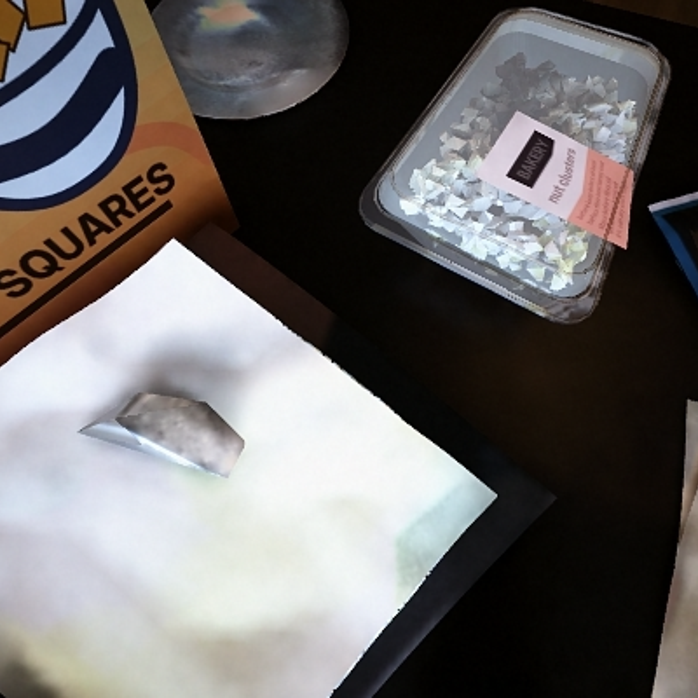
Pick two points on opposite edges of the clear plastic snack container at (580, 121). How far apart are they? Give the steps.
True span ≈ 12.0 cm
Opposite edges: (432, 97), (633, 197)
Span in the image = √((633 - 432)² + (197 - 97)²) = 225 px
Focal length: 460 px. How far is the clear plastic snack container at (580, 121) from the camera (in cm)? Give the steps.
Depth = focal length · true span / span in the image = 460 · 12.0 / 225 = 24.5 cm
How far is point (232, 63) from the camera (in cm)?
36.5
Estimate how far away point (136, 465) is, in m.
0.196
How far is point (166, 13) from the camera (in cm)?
37.8
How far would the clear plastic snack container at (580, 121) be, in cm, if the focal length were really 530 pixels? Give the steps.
Depth = focal length · true span / span in the image = 530 · 12.0 / 225 = 28.3 cm
